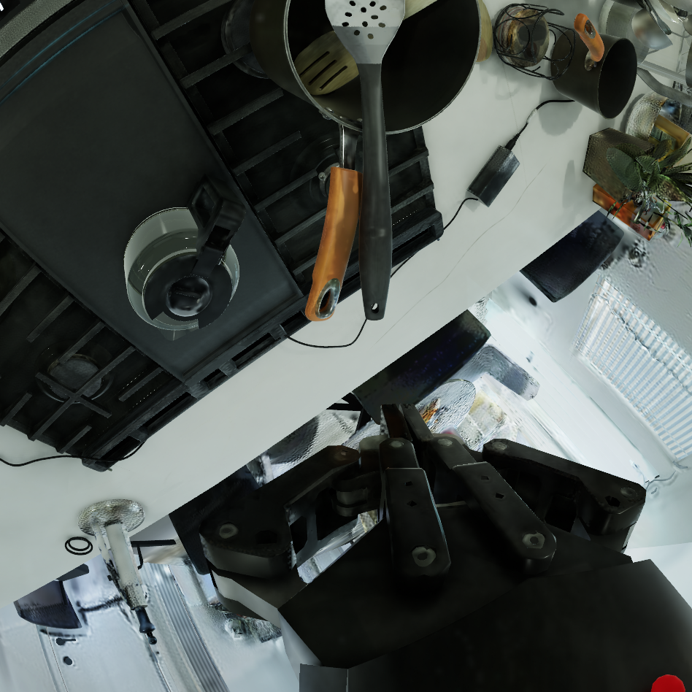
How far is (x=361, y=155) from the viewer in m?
0.49

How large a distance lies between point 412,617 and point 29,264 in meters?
0.51

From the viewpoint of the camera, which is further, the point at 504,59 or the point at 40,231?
the point at 504,59

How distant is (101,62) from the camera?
0.23 metres

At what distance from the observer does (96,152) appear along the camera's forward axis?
28.4 centimetres

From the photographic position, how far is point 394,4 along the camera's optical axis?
237 mm

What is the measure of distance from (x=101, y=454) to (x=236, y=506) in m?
0.62

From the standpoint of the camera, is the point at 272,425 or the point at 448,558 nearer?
the point at 448,558

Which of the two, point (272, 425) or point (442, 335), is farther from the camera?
point (442, 335)

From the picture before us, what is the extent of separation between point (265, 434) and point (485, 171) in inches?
27.90

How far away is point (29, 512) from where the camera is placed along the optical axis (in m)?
0.57

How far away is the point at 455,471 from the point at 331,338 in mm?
630

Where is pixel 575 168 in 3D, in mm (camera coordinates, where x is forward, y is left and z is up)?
(760, -567, 442)

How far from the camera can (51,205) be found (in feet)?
0.95

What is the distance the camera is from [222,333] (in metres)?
0.54

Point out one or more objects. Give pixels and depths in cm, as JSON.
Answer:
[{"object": "dark-handled utensil", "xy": [378, 242], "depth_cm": 30.9}, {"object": "potted plant", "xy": [607, 154], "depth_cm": 61.2}, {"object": "small saucepan", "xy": [600, 87], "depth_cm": 52.6}, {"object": "wire basket", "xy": [542, 76], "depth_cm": 41.3}]

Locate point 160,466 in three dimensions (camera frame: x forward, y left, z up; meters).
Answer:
(0.712, 0.391, -0.252)

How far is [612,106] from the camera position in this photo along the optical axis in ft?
1.69
